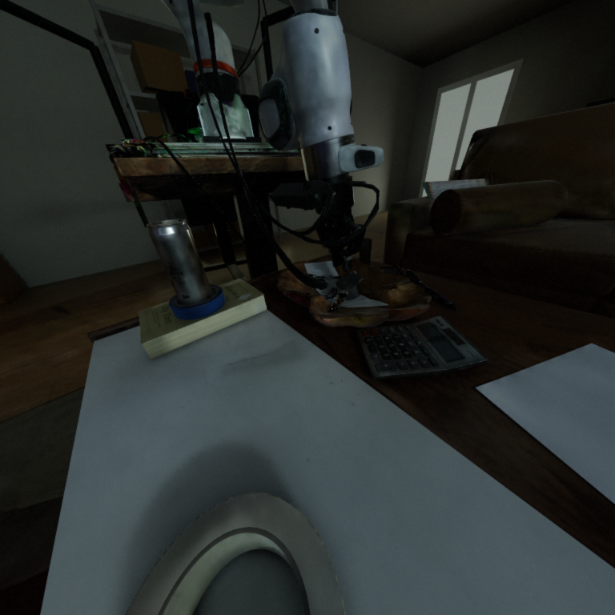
I want to know how far the surface at (129, 451) is from the camera. Use cm. Return JSON. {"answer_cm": 21.2}
Is it the surface at (577, 562) or the silver drink can near (172, 247) that's closer to the camera? Return JSON. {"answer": "surface at (577, 562)"}
Depth of the blue tape roll near (207, 307) from the viewer? Use cm. Return JSON. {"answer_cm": 36.3}
Distance of the book near (154, 342) from the lens? Use cm. Return JSON. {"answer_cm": 32.5}
Range to the sofa bolster cushion near (472, 207)? Use cm. Return JSON. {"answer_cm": 75.1}
